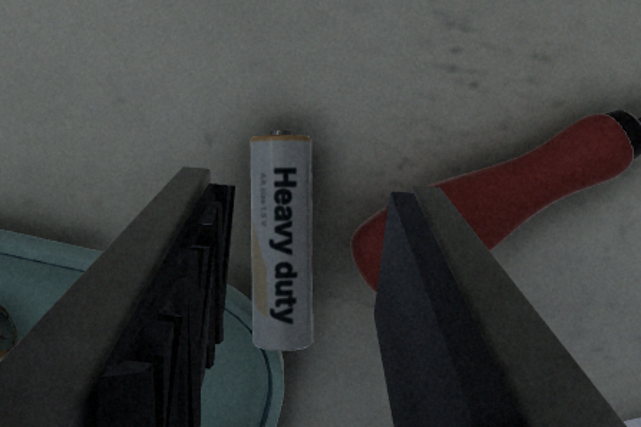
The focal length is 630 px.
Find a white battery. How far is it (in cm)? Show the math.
Location: (291, 271)
Edges: (281, 129), (281, 351)
Size in the image = 351 - 129 = 222 px
True size: about 5.0 cm
Depth = focal length * true size / size in the image = 630 * 5.0 / 222 = 14.2 cm
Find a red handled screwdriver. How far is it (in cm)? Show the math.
Location: (516, 189)
Edges: (586, 116), (613, 178)
Size in the image = sqrt((613 - 586)^2 + (178 - 116)^2) = 68 px
True size: about 1.6 cm
Depth = focal length * true size / size in the image = 630 * 1.6 / 68 = 14.8 cm
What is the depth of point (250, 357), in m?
0.166
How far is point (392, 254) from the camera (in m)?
0.078
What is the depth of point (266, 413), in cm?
16.7
